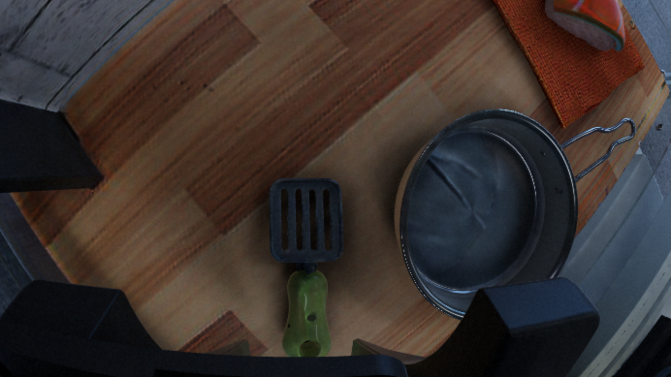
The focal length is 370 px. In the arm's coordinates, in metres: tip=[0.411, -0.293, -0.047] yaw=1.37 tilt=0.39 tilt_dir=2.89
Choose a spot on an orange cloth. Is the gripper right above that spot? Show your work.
Orange cloth: pixel (547, 44)
Where the gripper would land: (300, 337)
Gap right in the picture: about 0.142 m
Gap up in the picture: about 0.148 m
Picture right, in the arm's axes = (cos(yaw), sin(yaw)) = (cos(1.37), sin(1.37)) = (0.199, 0.980)
Picture up, in the arm's axes = (-sin(yaw), cos(yaw)) = (-0.980, 0.199)
Move = gap right * picture right + gap up * picture up = 0.142 * (0.199, 0.980) + 0.148 * (-0.980, 0.199) = (-0.117, 0.169) m
New position = tip + move = (0.411, -0.293) + (-0.117, 0.169) = (0.294, -0.124) m
Length of the move = sqrt((-0.117)^2 + 0.169^2) = 0.206 m
Lined up (within 0.02 m)? 0.206 >= 0.02, so no
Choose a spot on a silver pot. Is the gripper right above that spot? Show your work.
Silver pot: pixel (495, 217)
Where the gripper would land: (300, 337)
Gap right in the picture: about 0.105 m
Gap up in the picture: about 0.051 m
Picture right, in the arm's axes = (cos(yaw), sin(yaw)) = (cos(1.37), sin(1.37)) = (0.199, 0.980)
Picture up, in the arm's axes = (-sin(yaw), cos(yaw)) = (-0.980, 0.199)
Move = gap right * picture right + gap up * picture up = 0.105 * (0.199, 0.980) + 0.051 * (-0.980, 0.199) = (-0.029, 0.113) m
New position = tip + move = (0.411, -0.293) + (-0.029, 0.113) = (0.382, -0.180) m
Length of the move = sqrt((-0.029)^2 + 0.113^2) = 0.117 m
Lined up (within 0.02 m)? 0.117 >= 0.02, so no
